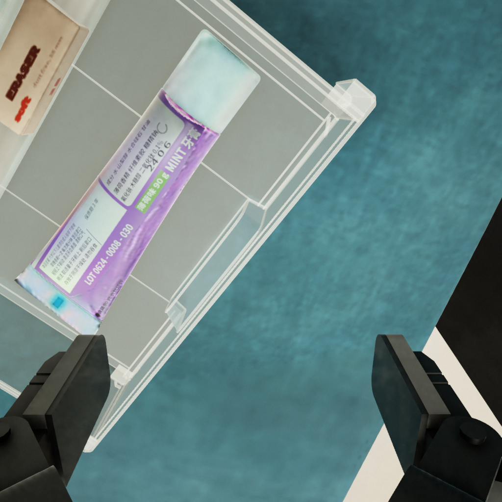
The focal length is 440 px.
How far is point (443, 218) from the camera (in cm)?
22.8
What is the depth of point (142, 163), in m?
0.190
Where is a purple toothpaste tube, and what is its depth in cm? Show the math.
Location: (120, 196)
Edges: (90, 186), (153, 235)
Size in pixels = √((153 − 90)² + (235 − 186)²) = 80 px
Real size ≈ 3.7 cm
Distance from the camera = focal length × real size / size in pixels = 440 × 3.7 / 80 = 20.4 cm
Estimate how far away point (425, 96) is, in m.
0.209
